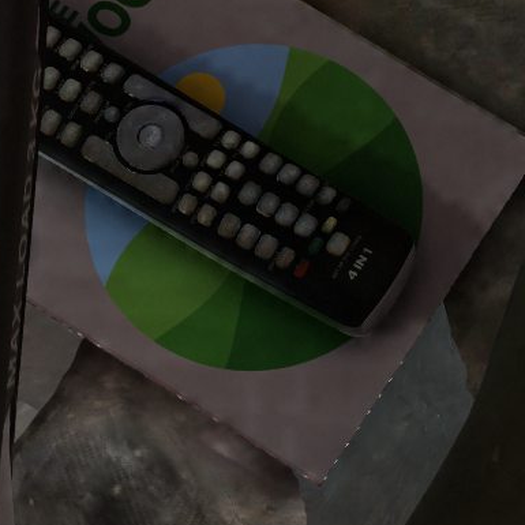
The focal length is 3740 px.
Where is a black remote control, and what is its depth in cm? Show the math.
Position in the image: (113, 97)
Edge pixels: (174, 236), (240, 128)
Size in the image = sqrt((240 - 174)**2 + (236 - 128)**2) = 127 px
True size ~ 4.8 cm
Distance from the camera = focal length * true size / size in the image = 3740 * 4.8 / 127 = 141.4 cm
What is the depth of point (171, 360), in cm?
140.3
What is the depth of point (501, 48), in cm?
141.2
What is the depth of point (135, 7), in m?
1.437
